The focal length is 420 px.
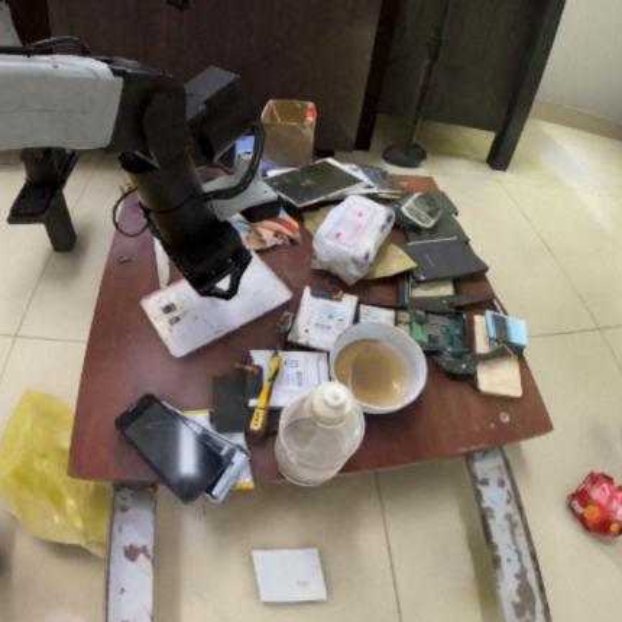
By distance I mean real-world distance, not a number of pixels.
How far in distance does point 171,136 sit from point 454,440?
436 millimetres

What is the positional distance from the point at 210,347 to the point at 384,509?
321 mm

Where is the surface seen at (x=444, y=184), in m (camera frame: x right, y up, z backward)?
(0.382, 0.350, -1.100)

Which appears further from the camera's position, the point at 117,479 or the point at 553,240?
the point at 553,240

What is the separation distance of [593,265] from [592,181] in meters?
0.615

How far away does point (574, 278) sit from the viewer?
0.905m

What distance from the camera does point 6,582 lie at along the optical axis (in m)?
0.366

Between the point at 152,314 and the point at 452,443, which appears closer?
the point at 452,443

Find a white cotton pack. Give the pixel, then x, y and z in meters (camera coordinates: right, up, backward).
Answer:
(358,243), at (0.064, 0.090, -0.554)

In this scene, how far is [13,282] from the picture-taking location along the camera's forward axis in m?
0.678

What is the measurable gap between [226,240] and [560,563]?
2.131 ft

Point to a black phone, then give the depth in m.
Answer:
(187, 479), 0.373 m

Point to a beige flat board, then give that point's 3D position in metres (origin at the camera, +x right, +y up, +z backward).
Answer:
(492, 381), at (0.237, -0.097, -0.511)

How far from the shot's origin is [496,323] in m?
0.558

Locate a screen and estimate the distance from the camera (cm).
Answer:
[330, 175], 70.6 cm

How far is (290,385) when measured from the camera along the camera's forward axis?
0.471m

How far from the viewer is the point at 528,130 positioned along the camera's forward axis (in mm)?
1541

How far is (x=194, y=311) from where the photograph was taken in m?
0.522

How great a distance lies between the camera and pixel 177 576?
0.434 meters

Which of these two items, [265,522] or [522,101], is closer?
[265,522]

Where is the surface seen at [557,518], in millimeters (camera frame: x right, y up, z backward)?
(382, -337, -524)

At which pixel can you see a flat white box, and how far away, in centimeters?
(277, 569), 44.6 centimeters
